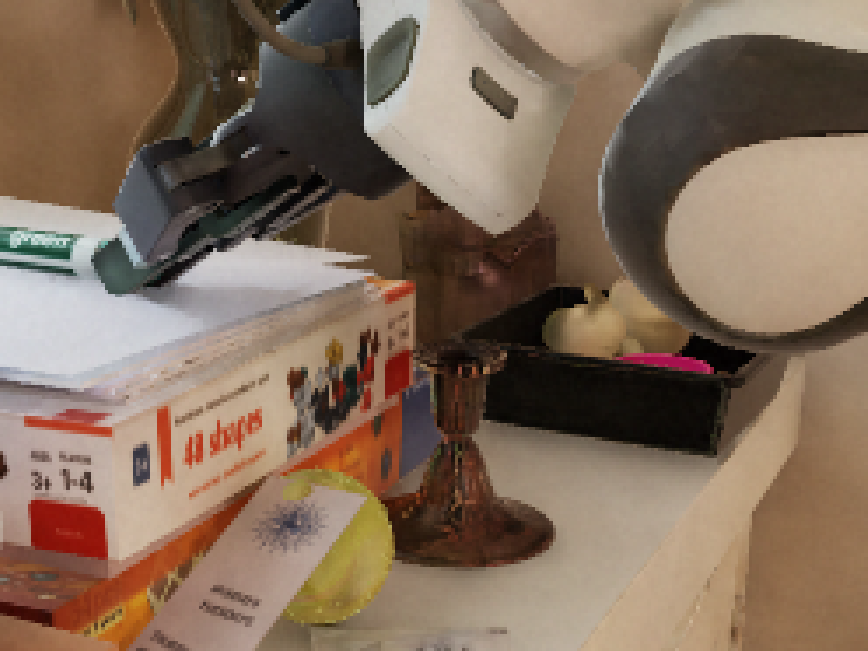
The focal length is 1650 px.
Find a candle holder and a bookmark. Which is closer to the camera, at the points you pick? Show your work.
Candle holder: pixel (488, 523), depth ~ 76.4 cm
Bookmark: pixel (281, 554), depth ~ 62.5 cm
Depths: 62.5 < 76.4
Answer: bookmark
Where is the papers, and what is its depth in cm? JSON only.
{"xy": [8, 337], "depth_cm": 61.3}
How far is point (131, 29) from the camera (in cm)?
111.8
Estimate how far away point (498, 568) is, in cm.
74.5
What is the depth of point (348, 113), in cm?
58.4
